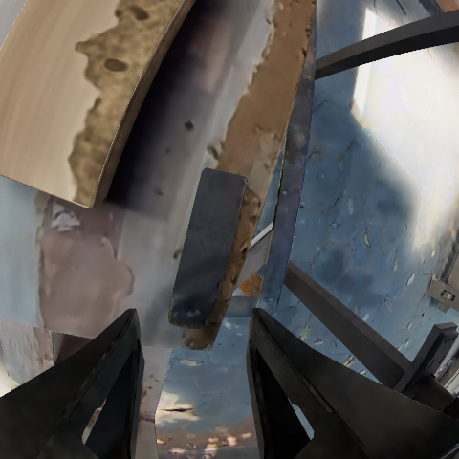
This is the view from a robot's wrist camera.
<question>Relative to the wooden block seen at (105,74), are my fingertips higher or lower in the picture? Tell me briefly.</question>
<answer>In the picture, the fingertips appear lower than the wooden block seen at (105,74).</answer>
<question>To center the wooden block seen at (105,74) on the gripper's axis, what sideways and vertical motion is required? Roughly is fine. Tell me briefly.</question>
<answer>Move 3 cm left and 9 cm up.</answer>
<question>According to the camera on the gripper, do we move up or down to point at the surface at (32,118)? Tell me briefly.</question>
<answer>Direction: up.</answer>
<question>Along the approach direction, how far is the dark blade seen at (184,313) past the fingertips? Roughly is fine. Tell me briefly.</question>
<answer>3 cm more.</answer>
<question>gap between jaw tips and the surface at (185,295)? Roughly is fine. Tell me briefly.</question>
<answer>Around 4 cm, I'd say.</answer>
